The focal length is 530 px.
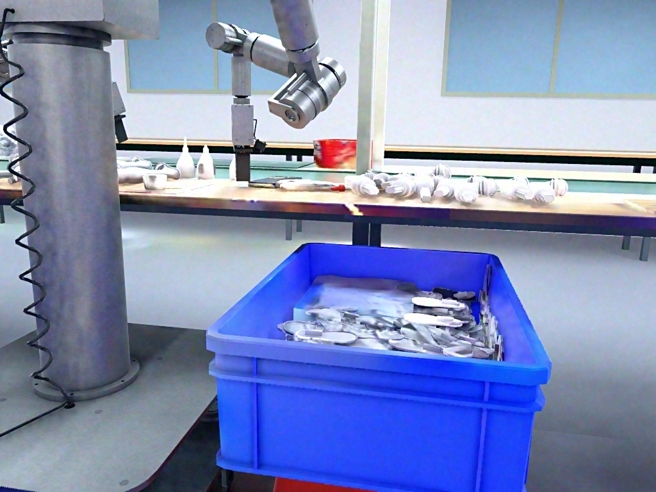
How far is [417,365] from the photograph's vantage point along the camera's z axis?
565 mm

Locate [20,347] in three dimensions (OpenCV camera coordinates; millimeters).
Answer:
(-678, 224, 1164)

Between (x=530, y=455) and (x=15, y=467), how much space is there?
1291 millimetres

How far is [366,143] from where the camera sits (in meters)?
1.245

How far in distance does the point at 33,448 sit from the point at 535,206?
94.0cm

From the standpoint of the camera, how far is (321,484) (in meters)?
0.758

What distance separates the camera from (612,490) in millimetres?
1361

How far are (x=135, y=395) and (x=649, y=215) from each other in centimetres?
96.8

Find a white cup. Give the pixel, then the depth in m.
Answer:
(152, 185), 1.091 m

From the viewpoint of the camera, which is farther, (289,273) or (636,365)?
(636,365)

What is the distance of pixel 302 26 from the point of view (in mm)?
859

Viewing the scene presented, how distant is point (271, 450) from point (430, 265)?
0.542 metres

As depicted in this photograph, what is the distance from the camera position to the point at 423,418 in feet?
1.933

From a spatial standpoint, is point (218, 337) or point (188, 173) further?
point (188, 173)

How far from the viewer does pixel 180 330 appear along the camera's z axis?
127.8 centimetres

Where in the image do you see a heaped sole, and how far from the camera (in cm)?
[326,336], 77.6 cm

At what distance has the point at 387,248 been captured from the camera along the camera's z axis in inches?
42.16

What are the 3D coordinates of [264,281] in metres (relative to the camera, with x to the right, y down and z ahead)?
(-0.099, 0.056, 0.827)

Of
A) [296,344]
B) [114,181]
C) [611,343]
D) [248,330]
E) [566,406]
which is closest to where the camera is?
[296,344]
